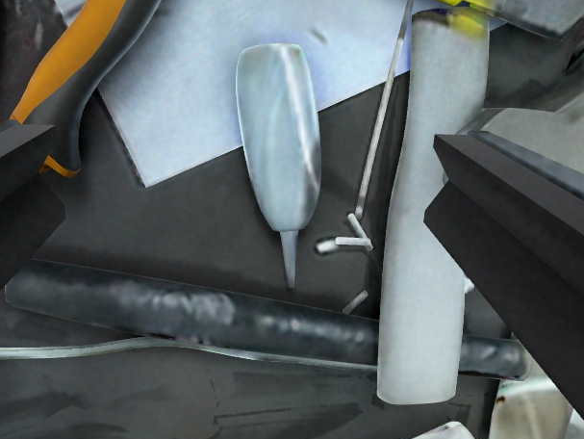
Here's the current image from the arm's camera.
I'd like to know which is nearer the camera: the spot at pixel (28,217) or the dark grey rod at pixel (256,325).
spot at pixel (28,217)
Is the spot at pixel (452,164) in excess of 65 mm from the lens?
yes
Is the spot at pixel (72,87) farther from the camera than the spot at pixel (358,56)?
no
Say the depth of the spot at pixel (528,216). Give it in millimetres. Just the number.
78
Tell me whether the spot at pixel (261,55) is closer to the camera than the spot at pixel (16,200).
no
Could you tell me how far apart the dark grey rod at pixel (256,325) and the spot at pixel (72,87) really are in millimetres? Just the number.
102
